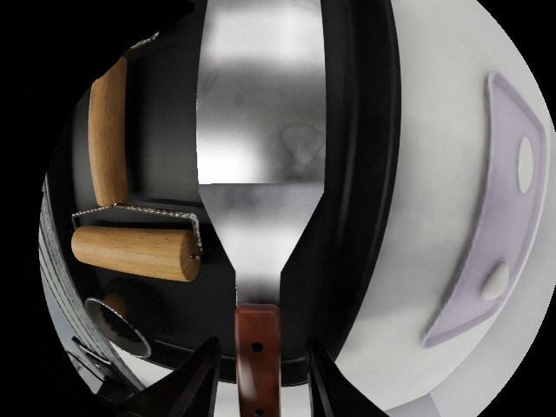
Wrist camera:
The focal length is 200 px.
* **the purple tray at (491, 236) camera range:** 11.8 centimetres
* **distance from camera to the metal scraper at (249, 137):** 9.7 centimetres
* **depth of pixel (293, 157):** 10.0 centimetres
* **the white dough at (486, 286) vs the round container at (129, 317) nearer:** the round container
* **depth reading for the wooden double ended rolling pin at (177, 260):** 8.7 centimetres
